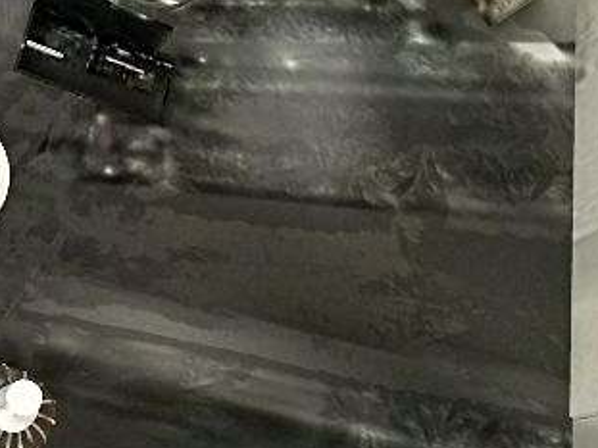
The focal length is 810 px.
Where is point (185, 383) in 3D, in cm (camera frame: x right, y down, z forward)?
(-13.8, 19.6, 97.1)

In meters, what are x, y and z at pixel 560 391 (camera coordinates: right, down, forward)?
(0.381, 0.254, 1.267)

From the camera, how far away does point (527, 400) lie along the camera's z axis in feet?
4.032

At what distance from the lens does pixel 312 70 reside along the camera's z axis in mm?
1270

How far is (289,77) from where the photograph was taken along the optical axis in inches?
48.89

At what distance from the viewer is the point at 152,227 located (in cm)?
103.3

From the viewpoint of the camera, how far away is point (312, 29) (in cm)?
130.1

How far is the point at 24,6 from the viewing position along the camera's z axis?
106.5 cm

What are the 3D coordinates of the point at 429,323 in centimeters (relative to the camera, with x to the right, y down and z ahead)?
(18.2, 14.6, 119.5)

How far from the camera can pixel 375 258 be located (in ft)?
3.911

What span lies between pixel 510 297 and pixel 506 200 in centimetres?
16.2

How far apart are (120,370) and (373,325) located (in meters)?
0.379

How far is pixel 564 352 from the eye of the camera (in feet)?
4.265

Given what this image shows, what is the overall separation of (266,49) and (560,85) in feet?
1.860

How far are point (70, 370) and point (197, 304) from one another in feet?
0.630

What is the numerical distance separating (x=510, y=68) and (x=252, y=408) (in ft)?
2.593

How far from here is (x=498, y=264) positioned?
51.33 inches
